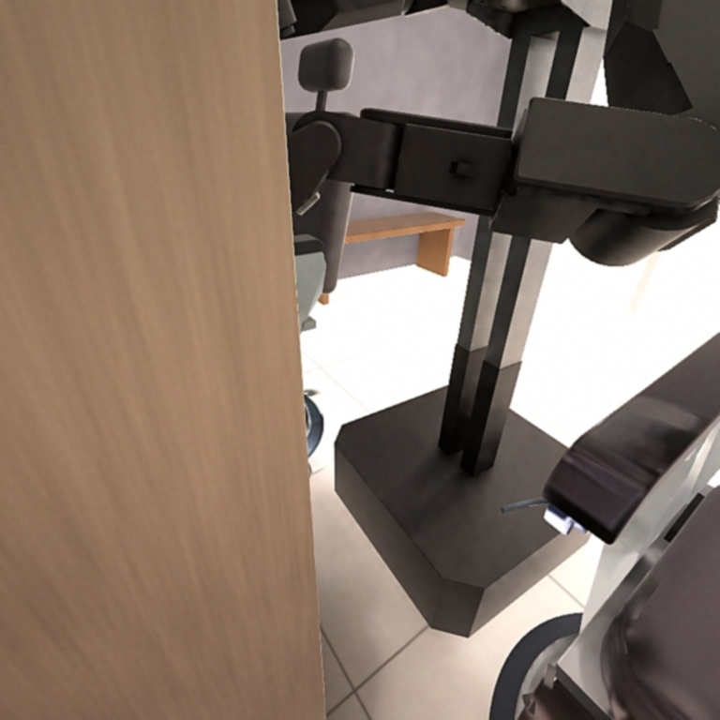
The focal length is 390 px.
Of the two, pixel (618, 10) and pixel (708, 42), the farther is pixel (618, 10).
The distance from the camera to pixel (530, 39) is 0.668 meters.
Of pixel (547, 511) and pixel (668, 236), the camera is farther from pixel (547, 511).
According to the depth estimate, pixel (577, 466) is 0.394 meters from the camera.
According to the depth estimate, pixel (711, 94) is 0.343 meters from the camera.
